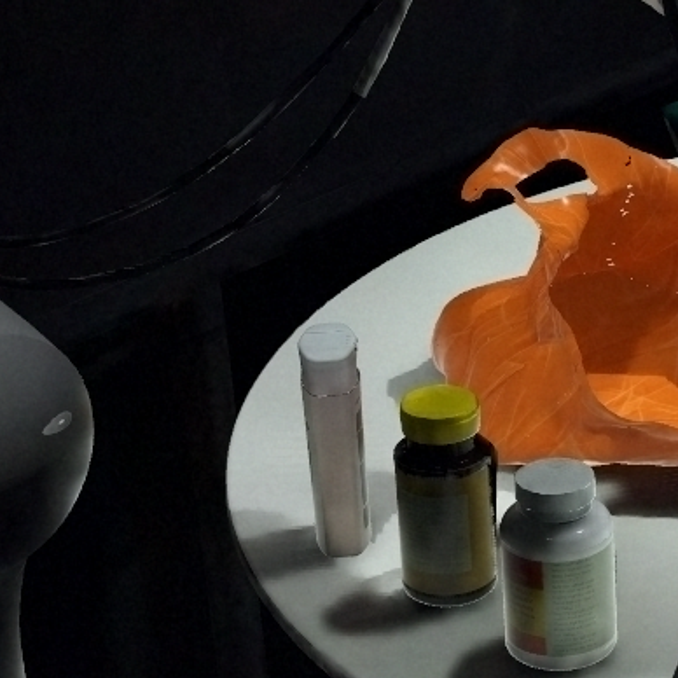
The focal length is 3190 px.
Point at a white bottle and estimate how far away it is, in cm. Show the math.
Location: (567, 582)
Edges: (503, 587), (614, 583)
Apparent span = sqrt((614 - 503)**2 + (587 - 583)**2) = 111 px
Real span ~ 5.5 cm
Depth = focal length * real span / apparent span = 3190 * 5.5 / 111 = 158.1 cm
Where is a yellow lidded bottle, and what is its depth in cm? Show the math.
Location: (458, 542)
Edges: (398, 523), (496, 518)
Apparent span = sqrt((496 - 398)**2 + (523 - 518)**2) = 98 px
Real span ~ 5.0 cm
Depth = focal length * real span / apparent span = 3190 * 5.0 / 98 = 162.8 cm
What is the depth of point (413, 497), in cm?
160.8
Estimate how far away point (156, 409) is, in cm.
259.8
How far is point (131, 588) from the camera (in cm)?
272.2
